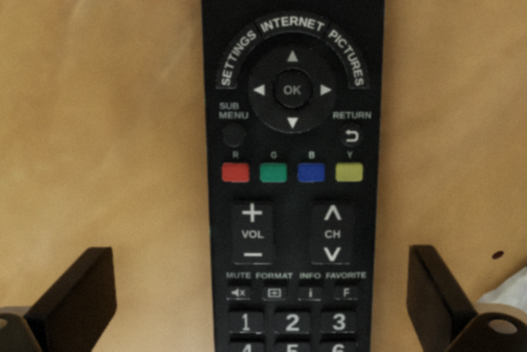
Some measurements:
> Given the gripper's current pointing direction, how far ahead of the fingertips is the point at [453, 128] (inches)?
0.6 in.
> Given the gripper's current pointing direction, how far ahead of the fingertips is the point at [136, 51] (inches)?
0.6 in.
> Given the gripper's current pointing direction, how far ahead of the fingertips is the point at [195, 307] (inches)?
0.6 in.
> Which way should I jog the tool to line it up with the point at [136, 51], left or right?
Left.
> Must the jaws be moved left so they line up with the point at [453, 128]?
No.
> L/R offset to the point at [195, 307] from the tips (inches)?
1.0 in left.
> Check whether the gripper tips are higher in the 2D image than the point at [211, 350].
Yes.
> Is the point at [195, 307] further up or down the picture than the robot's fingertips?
Down.
